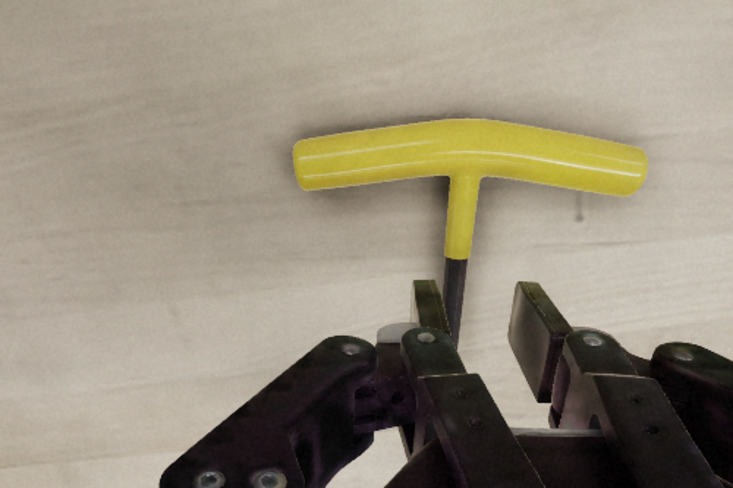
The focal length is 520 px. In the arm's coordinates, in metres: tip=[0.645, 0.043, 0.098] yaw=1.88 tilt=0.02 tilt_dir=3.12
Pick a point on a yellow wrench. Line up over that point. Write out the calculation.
Yellow wrench: pixel (491, 150)
Going straight down, the gripper lands at: (452, 260)
Offset right in the image ≈ 0.009 m
Offset up in the image ≈ 0.044 m
Image right, in the arm's axes = (cos(yaw), sin(yaw)) = (cos(1.88), sin(1.88)) = (-0.304, 0.953)
Image up, in the arm's axes = (-sin(yaw), cos(yaw)) = (-0.953, -0.304)
Move = offset right × image right + offset up × image up = 0.009 × (-0.304, 0.953) + 0.044 × (-0.953, -0.304) = (-0.045, -0.005) m
Goal = tip + move = (0.645, 0.043) + (-0.045, -0.005) = (0.600, 0.038) m
Distance to move = √((-0.045)² + (-0.005)²) = 0.045 m
Lined up to begin with (within 0.02 m)? 0.045 ≥ 0.02, so no
